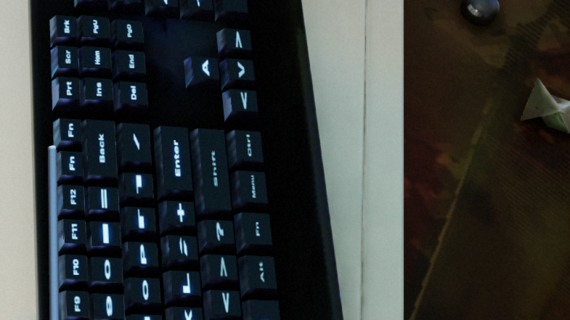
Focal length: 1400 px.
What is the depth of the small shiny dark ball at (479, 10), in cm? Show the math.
Physical size ≈ 2.7 cm
Edges: (460, 10), (499, 10)
Apparent size = 499 - 460 = 39 px
Depth = focal length × physical size / apparent size = 1400 × 2.7 / 39 = 96.9 cm
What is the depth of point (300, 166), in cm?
63.8
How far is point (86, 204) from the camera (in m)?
0.597
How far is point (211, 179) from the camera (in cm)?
61.4
